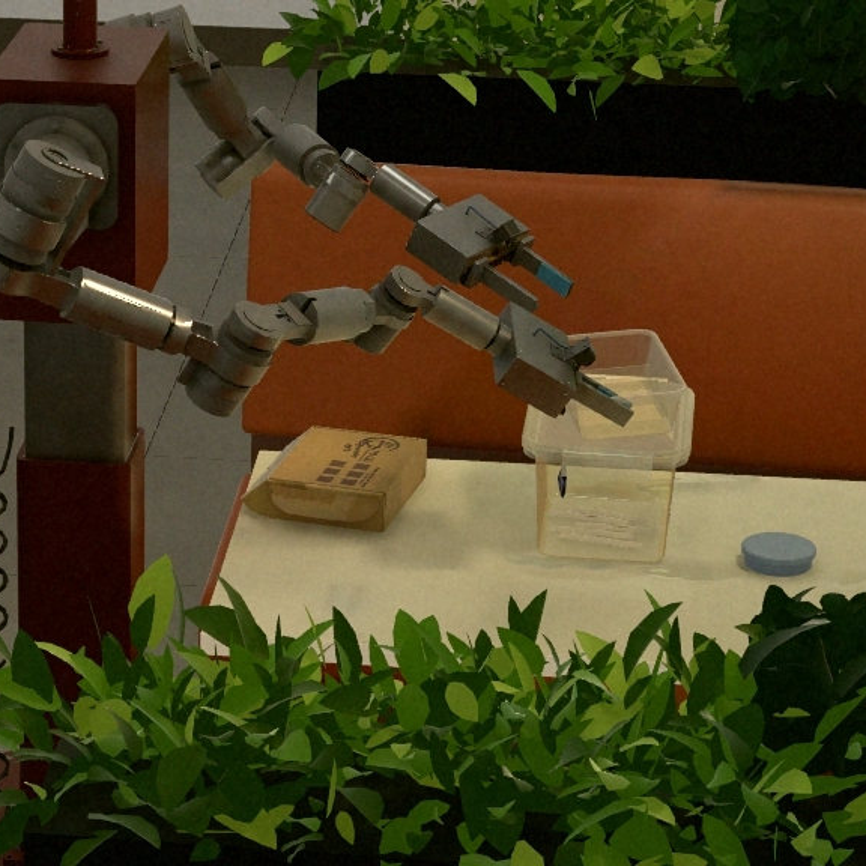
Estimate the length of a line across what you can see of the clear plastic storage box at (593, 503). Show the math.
Actual span: about 15.7 cm
Endpoints: (536, 500), (670, 509)
Span in the image = sqrt((670 - 536)^2 + (509 - 500)^2) = 134 px
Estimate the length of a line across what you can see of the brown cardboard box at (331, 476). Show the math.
Actual span: about 19.3 cm
Endpoints: (267, 469), (417, 487)
Span in the image = sqrt((417 - 267)^2 + (487 - 469)^2) = 151 px
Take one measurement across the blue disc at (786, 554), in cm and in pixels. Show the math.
Actual span: about 8.4 cm
Endpoints: (744, 554), (816, 554)
Span in the image = 816 - 744 = 72 px
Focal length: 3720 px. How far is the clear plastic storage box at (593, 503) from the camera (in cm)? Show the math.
Depth = focal length * actual span / span in the image = 3720 * 15.7 / 134 = 435.9 cm
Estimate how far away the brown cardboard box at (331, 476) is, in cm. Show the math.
Depth = focal length * actual span / span in the image = 3720 * 19.3 / 151 = 475.5 cm
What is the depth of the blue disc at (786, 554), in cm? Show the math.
Depth = focal length * actual span / span in the image = 3720 * 8.4 / 72 = 434.0 cm
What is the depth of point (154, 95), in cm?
432.3
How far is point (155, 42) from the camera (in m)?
4.35
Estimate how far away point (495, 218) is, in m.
4.63
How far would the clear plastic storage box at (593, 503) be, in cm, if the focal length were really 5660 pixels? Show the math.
Depth = focal length * actual span / span in the image = 5660 * 15.7 / 134 = 663.1 cm
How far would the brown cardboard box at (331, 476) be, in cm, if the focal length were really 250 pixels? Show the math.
Depth = focal length * actual span / span in the image = 250 * 19.3 / 151 = 32.0 cm
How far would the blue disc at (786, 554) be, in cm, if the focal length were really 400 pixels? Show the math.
Depth = focal length * actual span / span in the image = 400 * 8.4 / 72 = 46.7 cm
